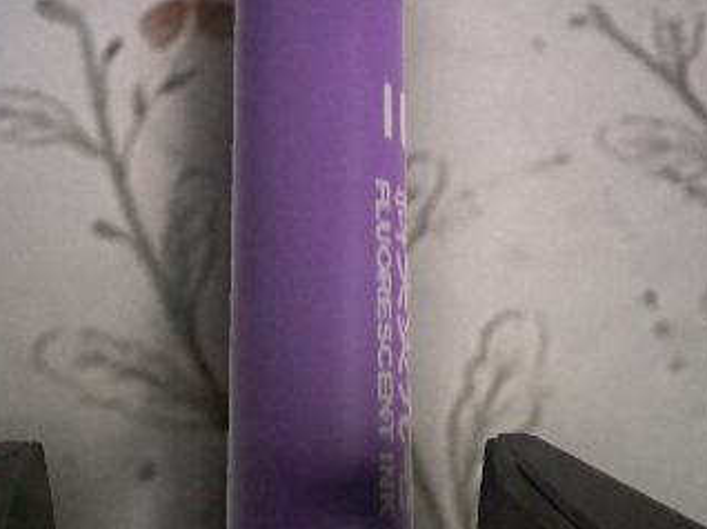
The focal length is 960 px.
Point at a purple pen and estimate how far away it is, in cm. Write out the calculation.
Location: (332, 81)
Opposite edges: (231, 228), (406, 228)
Apparent size = 406 - 231 = 175 px
True size ≈ 1.4 cm
Depth = focal length * true size / apparent size = 960 * 1.4 / 175 = 7.7 cm
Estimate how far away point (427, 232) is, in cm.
9.0
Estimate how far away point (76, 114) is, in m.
0.092
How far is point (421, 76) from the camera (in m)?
0.092
